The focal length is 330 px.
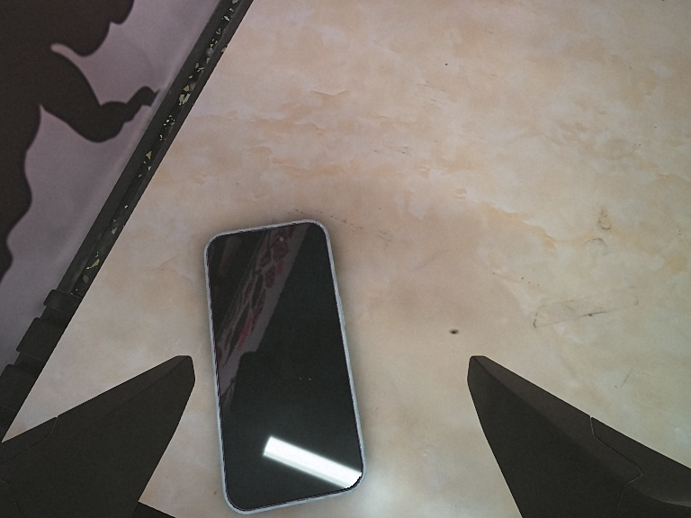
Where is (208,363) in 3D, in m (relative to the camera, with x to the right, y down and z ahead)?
(-0.079, 0.061, 0.190)

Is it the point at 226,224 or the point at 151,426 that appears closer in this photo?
the point at 151,426

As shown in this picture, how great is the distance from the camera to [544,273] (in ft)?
0.678

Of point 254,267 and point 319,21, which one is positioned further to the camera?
point 319,21

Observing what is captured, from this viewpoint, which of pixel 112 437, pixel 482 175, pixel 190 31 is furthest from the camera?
pixel 190 31

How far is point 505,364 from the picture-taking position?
0.193 metres

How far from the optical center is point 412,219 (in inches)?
8.39

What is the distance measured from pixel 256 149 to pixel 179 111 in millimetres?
118

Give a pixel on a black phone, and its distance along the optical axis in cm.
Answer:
(309,441), 17.2 cm

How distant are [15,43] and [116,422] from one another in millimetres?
235

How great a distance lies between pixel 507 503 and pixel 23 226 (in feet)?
1.117

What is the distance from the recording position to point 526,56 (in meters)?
0.246

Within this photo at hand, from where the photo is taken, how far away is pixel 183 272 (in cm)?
20.2

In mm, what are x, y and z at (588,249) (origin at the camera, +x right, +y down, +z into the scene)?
(156, -6, 211)

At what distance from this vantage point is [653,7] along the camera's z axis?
0.850 feet

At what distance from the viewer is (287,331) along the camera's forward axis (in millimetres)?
184

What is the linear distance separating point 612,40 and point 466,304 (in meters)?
0.239

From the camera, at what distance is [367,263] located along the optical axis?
0.206 meters
